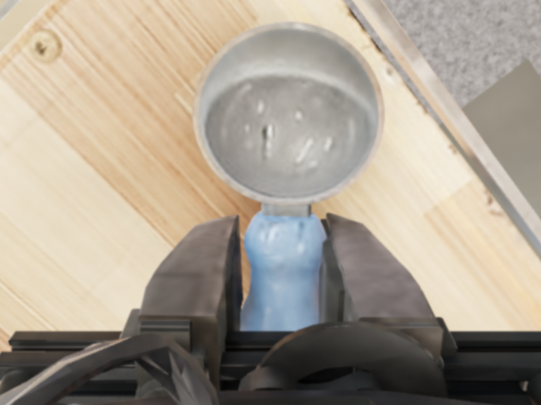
Going straight from the surface at 253,75 to the blue-handled utensil at 252,106 covers 7mm.
Going straight from the surface at 134,57 to the surface at 251,151 covers 44mm.
Going straight from the surface at 420,242 to the surface at 121,277 covers 88mm.
